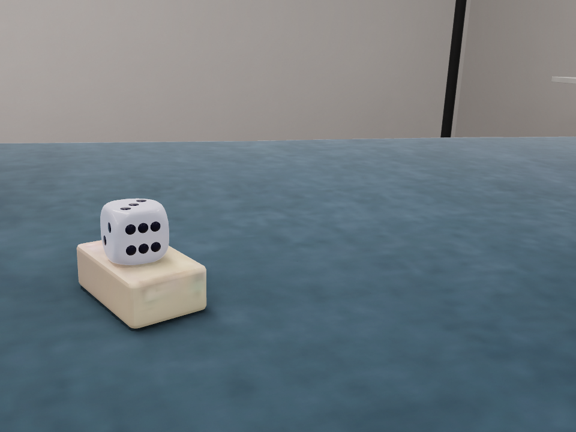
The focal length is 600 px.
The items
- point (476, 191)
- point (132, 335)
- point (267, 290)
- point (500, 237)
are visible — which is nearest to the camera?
point (132, 335)

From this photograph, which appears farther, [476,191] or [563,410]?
[476,191]

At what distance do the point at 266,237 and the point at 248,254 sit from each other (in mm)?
25

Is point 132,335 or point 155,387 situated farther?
point 132,335

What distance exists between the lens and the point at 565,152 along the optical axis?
0.546m

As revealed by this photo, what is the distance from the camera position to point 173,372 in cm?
15.2

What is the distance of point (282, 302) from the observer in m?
0.196

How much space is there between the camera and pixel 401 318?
0.188 m

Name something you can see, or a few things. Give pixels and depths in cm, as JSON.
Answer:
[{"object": "white die", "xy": [143, 232], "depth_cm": 18.0}, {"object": "cream block", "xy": [125, 285], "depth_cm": 17.0}]

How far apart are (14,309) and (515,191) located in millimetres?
298

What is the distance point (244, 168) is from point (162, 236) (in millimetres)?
226

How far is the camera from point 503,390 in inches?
5.89

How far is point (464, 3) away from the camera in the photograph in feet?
4.032

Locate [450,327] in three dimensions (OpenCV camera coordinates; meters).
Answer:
(0.050, 0.034, 0.183)

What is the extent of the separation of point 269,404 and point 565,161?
0.437m

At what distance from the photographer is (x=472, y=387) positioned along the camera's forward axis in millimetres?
151

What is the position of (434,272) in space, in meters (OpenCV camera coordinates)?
(0.056, 0.021, 0.229)

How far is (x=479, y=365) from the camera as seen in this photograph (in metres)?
0.161
